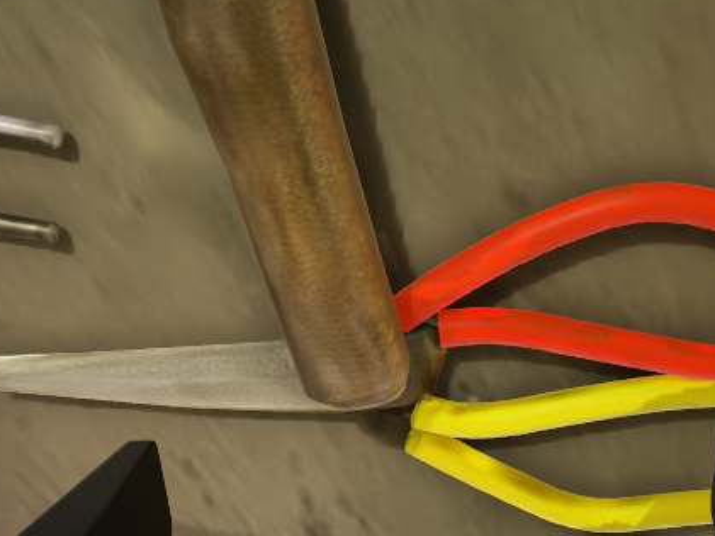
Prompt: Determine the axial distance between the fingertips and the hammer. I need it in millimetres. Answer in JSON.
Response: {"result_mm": 92}

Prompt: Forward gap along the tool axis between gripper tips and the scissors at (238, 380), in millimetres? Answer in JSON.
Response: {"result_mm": 113}

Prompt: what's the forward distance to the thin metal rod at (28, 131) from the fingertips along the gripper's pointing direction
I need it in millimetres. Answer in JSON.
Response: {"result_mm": 114}

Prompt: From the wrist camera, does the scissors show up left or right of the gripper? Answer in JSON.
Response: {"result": "left"}

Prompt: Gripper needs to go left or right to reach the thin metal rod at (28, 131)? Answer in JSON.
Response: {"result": "left"}

